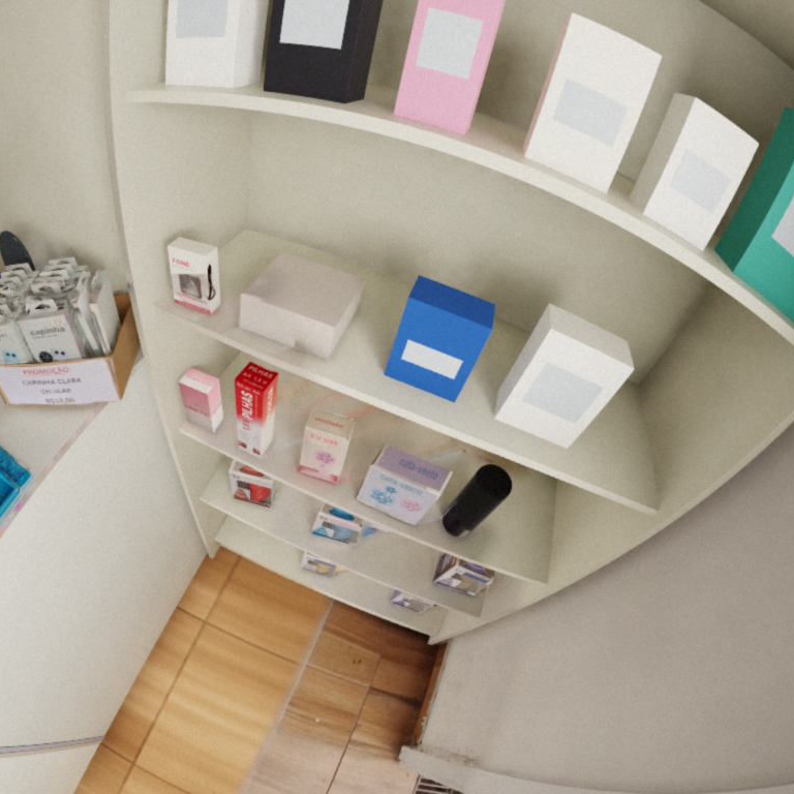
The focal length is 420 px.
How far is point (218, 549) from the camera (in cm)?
149.1
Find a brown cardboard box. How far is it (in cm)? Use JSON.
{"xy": [105, 380], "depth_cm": 57.1}
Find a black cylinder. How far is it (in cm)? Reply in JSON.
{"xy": [481, 498], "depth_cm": 68.7}
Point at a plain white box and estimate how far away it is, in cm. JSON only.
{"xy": [268, 305], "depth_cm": 56.0}
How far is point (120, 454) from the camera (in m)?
0.72
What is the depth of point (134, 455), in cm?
77.9
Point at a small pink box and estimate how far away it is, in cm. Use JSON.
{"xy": [195, 388], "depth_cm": 78.3}
